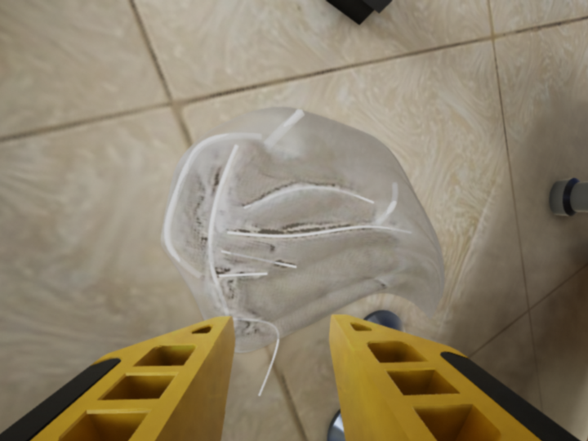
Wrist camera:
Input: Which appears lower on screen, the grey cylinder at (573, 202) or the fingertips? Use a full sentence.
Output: The fingertips are lower in the picture.
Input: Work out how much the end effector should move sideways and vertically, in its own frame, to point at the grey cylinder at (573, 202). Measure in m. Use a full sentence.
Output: The in-plane displacement from the gripper axis to the grey cylinder at (573, 202) amounts to 0.313 metres right and 0.024 metres down.
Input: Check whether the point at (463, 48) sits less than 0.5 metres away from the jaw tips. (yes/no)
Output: yes
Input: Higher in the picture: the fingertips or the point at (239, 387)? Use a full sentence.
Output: The fingertips are higher in the picture.
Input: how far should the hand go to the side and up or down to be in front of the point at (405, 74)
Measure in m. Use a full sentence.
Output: The horizontal and vertical correction to target the point at (405, 74) is 0.100 metres right and 0.091 metres up.
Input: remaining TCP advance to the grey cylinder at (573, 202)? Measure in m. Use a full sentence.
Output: The approach depth from the fingertips to the grey cylinder at (573, 202) is about 0.191 metres.
